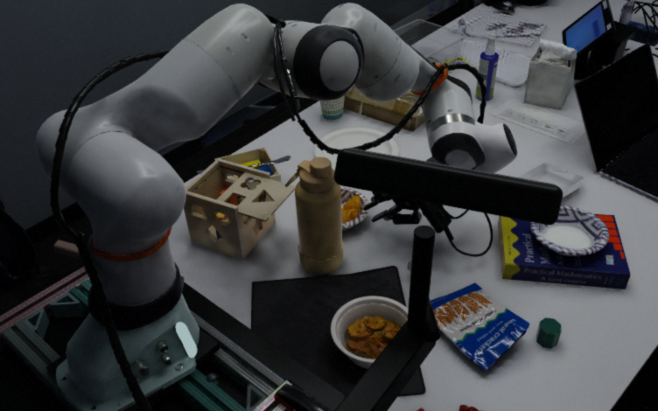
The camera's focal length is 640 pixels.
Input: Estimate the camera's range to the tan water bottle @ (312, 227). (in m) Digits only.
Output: 1.26
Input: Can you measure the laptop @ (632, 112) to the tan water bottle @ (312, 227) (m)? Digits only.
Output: 0.96
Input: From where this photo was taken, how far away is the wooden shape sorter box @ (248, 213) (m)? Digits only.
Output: 1.31
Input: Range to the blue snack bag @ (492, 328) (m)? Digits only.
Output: 1.18
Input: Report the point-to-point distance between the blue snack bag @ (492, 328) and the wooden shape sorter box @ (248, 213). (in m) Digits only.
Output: 0.52
